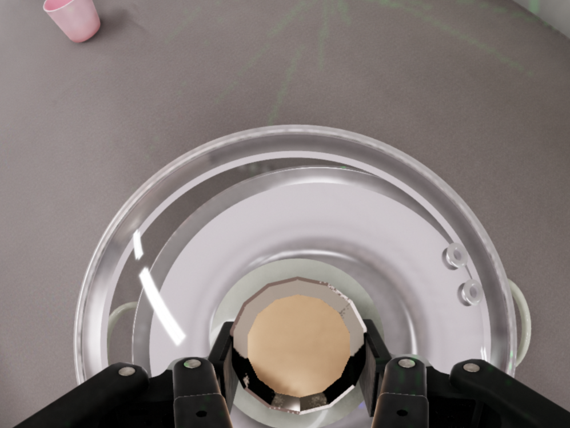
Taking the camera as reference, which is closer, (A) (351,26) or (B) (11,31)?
(A) (351,26)

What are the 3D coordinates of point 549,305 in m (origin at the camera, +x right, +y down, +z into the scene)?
(0.285, 0.098, 0.329)

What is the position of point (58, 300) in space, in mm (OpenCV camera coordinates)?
(-257, 96, 366)

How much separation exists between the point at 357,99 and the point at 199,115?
0.622 ft

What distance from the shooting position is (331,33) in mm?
472

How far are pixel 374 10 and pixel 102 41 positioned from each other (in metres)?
0.420

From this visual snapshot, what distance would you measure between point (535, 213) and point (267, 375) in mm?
388

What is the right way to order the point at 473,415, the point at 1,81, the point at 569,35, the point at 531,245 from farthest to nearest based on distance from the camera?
the point at 1,81 > the point at 569,35 > the point at 531,245 > the point at 473,415

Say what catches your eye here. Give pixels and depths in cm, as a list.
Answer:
- cooking pot (519,299): 22.8 cm
- pink cup (71,18): 45.4 cm

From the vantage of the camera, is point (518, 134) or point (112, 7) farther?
point (112, 7)

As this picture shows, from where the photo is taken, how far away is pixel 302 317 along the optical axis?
0.122 metres

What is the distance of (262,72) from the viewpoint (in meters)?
0.453

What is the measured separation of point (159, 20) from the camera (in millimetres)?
509

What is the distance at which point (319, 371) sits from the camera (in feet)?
0.382

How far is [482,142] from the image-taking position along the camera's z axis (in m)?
0.401

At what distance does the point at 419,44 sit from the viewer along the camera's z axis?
45.9 cm

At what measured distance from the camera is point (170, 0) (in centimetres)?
52.7

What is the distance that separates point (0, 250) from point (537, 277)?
2.124 feet
